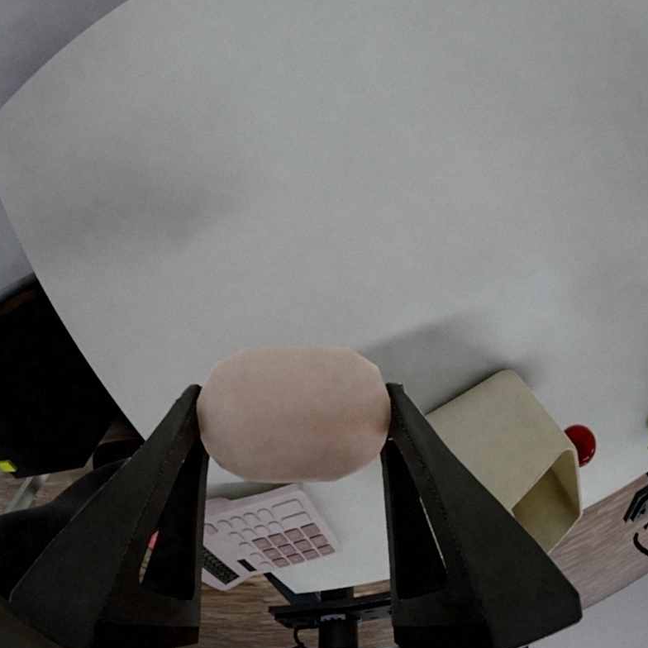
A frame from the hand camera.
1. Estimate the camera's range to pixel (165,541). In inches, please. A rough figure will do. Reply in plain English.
The camera sees pixel (165,541) at a depth of 3 in.
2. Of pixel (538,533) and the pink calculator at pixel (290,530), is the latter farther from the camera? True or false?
true
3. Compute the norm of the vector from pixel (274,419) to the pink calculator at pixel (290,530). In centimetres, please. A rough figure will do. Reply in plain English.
The 3D distance between pixel (274,419) and the pink calculator at pixel (290,530) comes to 26 cm.
